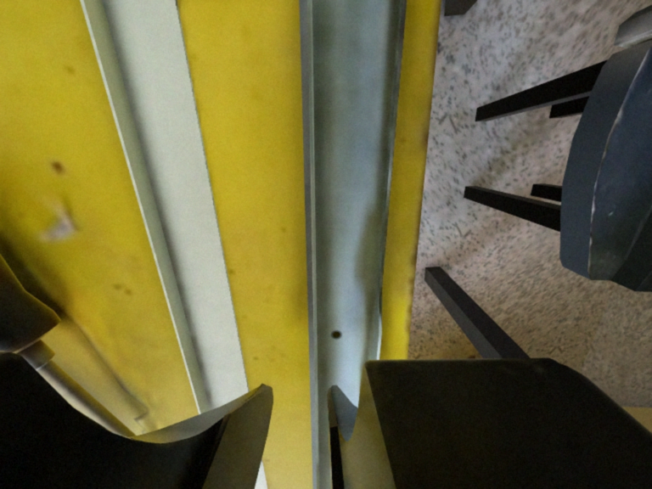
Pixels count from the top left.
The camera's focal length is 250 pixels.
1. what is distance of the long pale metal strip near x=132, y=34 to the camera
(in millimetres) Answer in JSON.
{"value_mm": 93}
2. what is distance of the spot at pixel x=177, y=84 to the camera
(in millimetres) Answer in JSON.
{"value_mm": 99}
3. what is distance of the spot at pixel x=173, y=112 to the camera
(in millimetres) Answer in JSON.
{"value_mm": 102}
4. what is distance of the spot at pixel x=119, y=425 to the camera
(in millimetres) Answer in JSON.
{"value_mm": 154}
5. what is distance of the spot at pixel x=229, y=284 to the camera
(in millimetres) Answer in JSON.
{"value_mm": 131}
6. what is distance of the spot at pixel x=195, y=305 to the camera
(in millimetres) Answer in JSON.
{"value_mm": 134}
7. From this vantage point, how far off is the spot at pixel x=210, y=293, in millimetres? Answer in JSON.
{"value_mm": 131}
